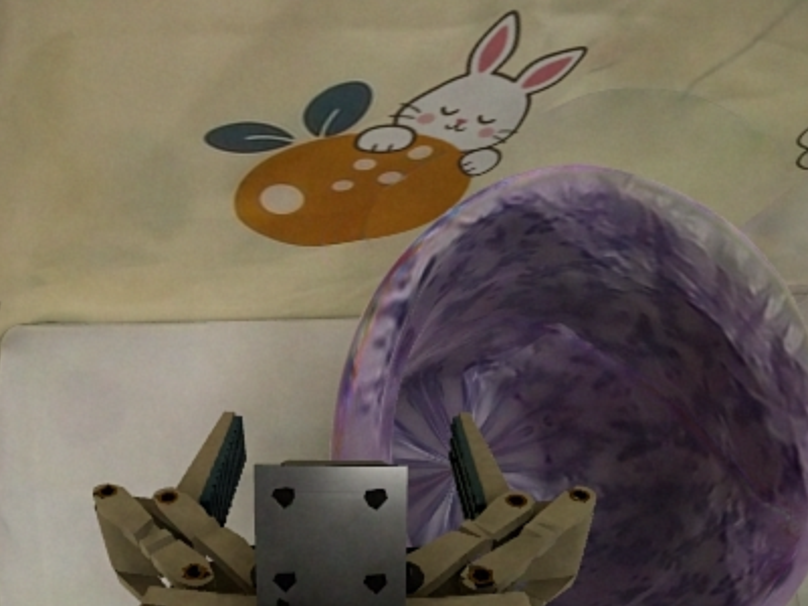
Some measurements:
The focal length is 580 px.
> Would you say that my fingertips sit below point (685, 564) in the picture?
no
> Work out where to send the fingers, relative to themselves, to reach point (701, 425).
right 219 millimeters; down 58 millimeters; forward 81 millimeters
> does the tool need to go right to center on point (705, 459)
yes
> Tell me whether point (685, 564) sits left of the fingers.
no
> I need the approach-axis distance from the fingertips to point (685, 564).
17 millimeters
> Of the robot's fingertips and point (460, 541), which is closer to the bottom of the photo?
point (460, 541)
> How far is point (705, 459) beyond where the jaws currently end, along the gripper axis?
69 millimeters
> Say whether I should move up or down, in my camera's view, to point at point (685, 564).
down
